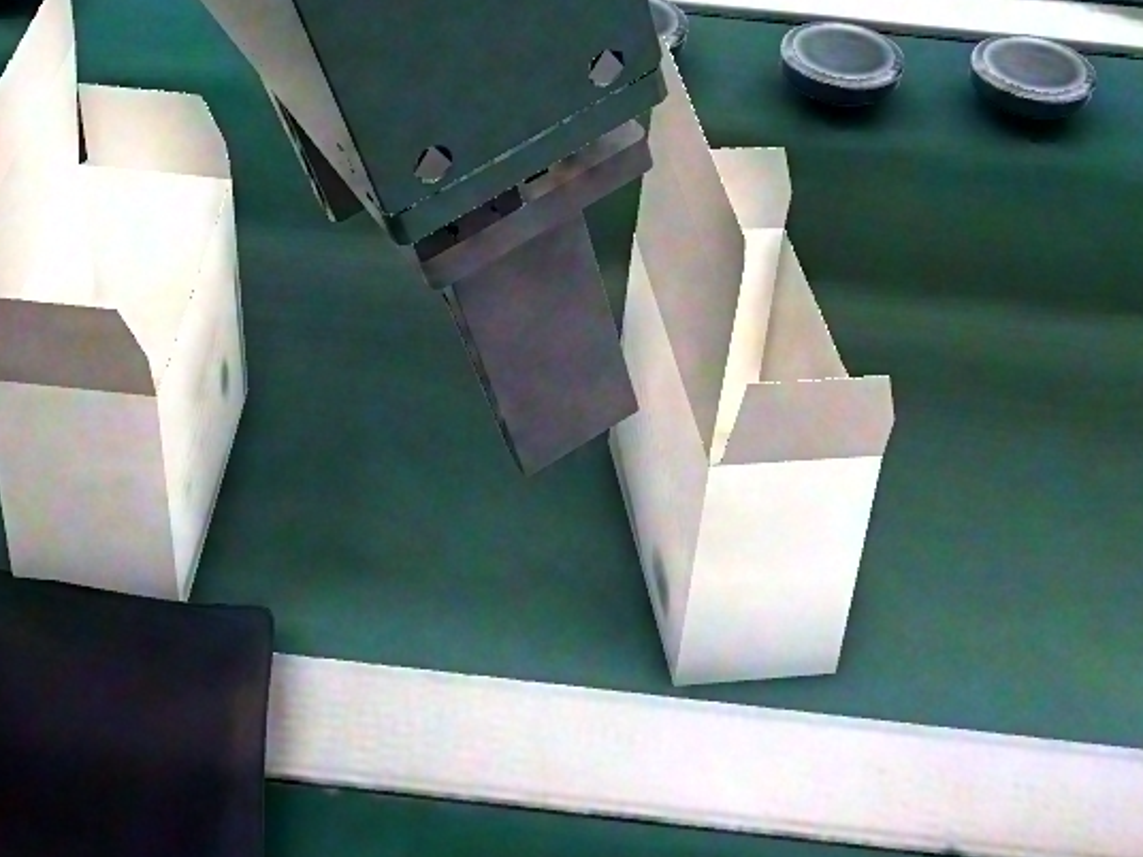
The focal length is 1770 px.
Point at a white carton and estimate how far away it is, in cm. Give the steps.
Position in the image: (719, 542)
Endpoints: (720, 681), (784, 154)
Span in pixels = sqrt((784 - 720)**2 + (681 - 154)**2) = 531 px
Real span ~ 15.9 cm
Depth = focal length * real span / span in pixels = 1770 * 15.9 / 531 = 53.0 cm
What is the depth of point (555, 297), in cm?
28.9
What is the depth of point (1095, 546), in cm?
58.0
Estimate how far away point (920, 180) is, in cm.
73.6
